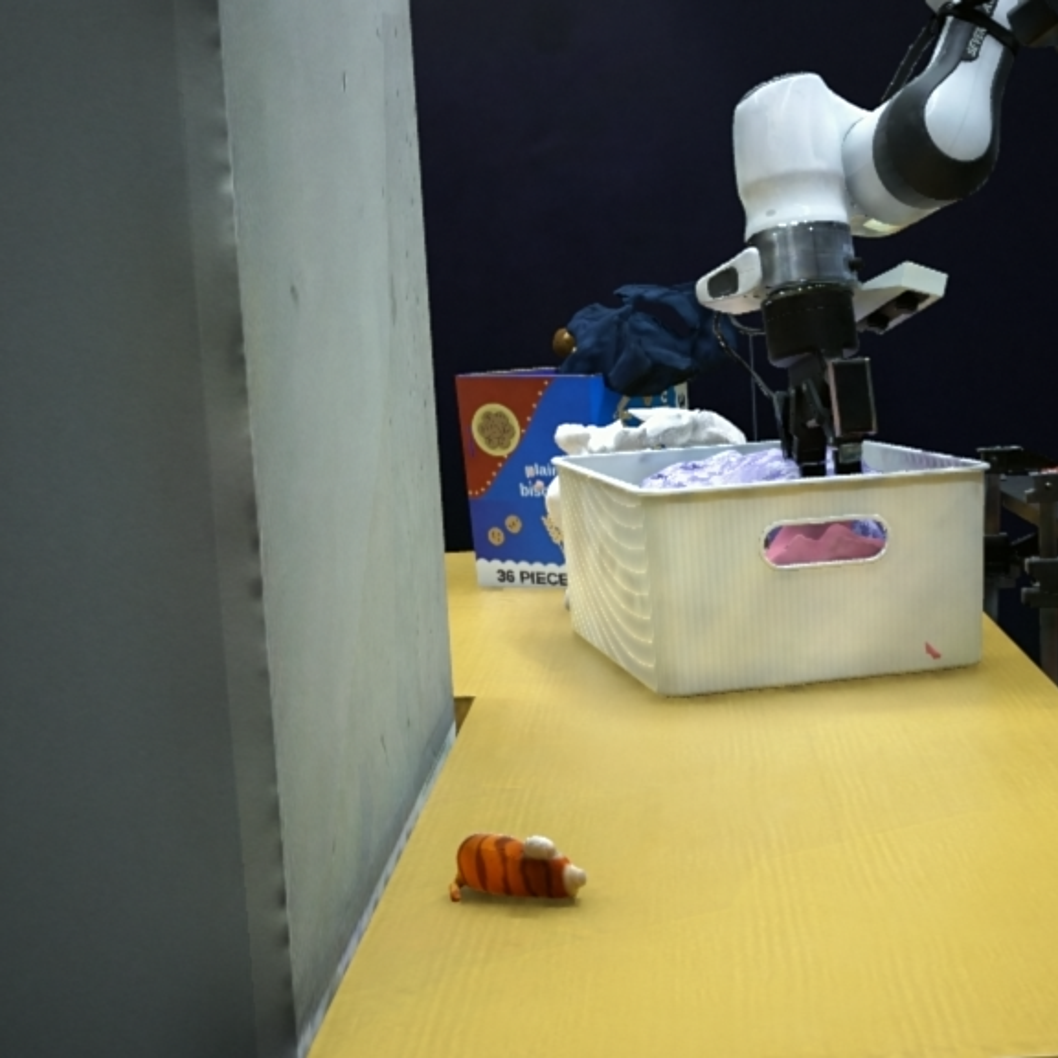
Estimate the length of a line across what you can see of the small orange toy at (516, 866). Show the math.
Real span ≈ 2.9 cm
Edge pixels: (516, 839), (518, 895)
Span in pixels = √((518 − 516)² + (895 − 839)²) = 56 px
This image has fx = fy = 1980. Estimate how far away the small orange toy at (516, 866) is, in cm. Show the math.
Distance = focal length × real span / span in pixels = 1980 × 2.9 / 56 = 102.5 cm
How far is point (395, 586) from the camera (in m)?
1.258
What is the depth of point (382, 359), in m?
1.252
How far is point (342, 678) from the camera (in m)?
1.032
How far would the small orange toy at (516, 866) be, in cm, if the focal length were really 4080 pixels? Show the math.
Distance = focal length × real span / span in pixels = 4080 × 2.9 / 56 = 211.3 cm
